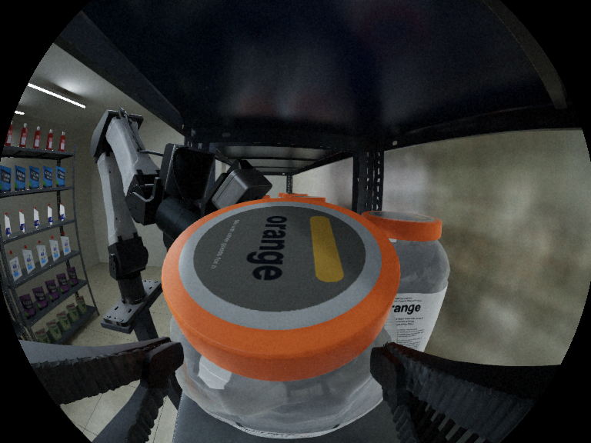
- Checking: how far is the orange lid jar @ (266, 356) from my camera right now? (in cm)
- about 4.6 cm
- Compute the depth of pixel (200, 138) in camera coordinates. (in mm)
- about 342 mm
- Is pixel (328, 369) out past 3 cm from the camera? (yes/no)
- yes
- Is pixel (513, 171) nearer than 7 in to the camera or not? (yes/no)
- no
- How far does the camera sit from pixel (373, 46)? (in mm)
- about 109 mm
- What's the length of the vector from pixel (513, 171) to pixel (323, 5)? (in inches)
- about 23.8 in
